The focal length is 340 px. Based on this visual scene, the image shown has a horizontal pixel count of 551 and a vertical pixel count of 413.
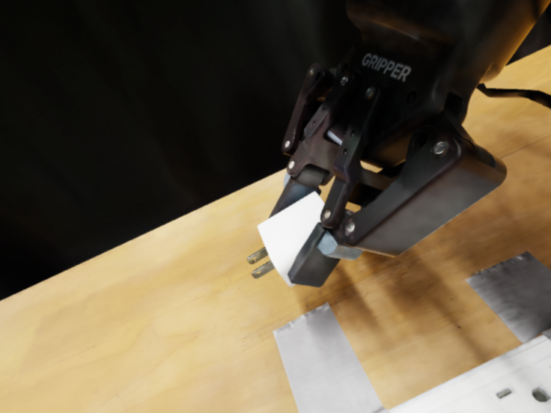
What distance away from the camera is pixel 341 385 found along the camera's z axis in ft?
0.68

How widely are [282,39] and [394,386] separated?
359mm

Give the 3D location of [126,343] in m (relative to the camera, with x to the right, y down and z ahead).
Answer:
(-0.133, 0.121, 0.298)

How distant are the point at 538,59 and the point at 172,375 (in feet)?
1.75

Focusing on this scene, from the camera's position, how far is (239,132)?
42.9 cm

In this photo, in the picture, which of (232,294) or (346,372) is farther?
(232,294)

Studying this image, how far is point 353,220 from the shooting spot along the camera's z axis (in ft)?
0.47

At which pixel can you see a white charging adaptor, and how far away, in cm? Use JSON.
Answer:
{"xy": [298, 220], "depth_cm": 19.3}

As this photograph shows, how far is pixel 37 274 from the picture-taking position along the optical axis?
0.47 metres

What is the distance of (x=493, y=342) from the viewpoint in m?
0.20

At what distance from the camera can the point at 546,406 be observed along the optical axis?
14.6 centimetres

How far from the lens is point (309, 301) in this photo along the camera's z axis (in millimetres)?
264

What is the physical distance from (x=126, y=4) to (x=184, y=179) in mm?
204

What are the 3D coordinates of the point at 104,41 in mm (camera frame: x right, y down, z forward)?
(-179, -173, 354)

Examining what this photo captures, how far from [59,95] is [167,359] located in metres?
0.30

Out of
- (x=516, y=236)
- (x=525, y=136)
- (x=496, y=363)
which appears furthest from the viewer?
(x=525, y=136)

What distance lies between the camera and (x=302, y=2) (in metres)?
0.38

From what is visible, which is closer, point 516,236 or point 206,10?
point 516,236
